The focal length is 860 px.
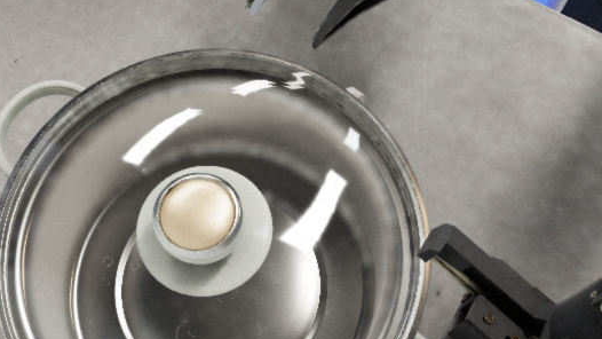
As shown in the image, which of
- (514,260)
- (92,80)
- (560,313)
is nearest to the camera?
(560,313)

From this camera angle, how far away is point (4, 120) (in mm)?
510

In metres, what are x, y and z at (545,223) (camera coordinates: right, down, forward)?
(0.174, 0.039, 0.615)

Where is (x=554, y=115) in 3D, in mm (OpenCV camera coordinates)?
(189, -40, 645)

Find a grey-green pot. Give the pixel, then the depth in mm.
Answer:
[52, 86], 518 mm

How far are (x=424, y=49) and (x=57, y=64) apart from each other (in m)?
0.280

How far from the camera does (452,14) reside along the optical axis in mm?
675

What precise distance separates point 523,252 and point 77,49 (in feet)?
1.199

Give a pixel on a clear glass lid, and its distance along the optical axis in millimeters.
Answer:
(262, 259), 435 millimeters

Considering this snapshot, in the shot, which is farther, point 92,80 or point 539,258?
point 92,80

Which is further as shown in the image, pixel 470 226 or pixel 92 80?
pixel 92 80

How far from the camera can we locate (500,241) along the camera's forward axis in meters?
0.611

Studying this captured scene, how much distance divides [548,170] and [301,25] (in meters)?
0.216

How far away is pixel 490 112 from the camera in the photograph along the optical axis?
25.42 inches

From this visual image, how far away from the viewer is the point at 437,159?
2.075 ft

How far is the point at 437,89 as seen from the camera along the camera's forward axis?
2.140 ft

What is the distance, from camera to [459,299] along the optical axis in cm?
59.6

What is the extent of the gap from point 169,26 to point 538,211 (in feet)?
1.018

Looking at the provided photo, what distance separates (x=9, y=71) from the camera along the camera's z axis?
65.8cm
